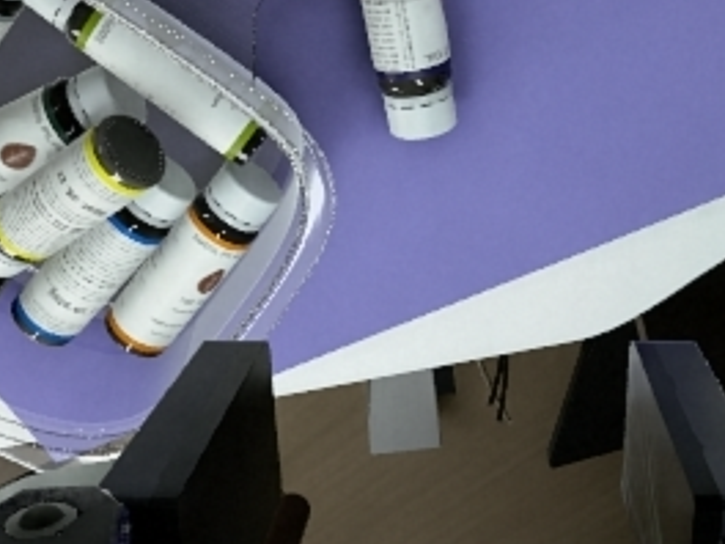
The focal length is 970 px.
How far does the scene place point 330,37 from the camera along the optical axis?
315mm

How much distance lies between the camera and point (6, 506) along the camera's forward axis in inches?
2.99

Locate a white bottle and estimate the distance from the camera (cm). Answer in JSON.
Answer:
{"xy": [396, 48], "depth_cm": 29.1}

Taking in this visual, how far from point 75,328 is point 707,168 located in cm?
22.4

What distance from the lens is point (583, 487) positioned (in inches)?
51.76

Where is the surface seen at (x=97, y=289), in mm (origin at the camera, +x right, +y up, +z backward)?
(-88, -7, -341)

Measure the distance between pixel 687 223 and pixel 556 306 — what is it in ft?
0.183

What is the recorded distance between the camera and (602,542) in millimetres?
1358

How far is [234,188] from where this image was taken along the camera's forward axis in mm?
318

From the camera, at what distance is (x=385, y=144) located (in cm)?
33.0

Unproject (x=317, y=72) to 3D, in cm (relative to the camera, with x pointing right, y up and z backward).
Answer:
(-1.3, 6.4, -32.1)

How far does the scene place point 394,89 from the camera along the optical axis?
0.977ft

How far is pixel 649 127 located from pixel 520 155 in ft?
0.143

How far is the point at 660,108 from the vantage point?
312 millimetres
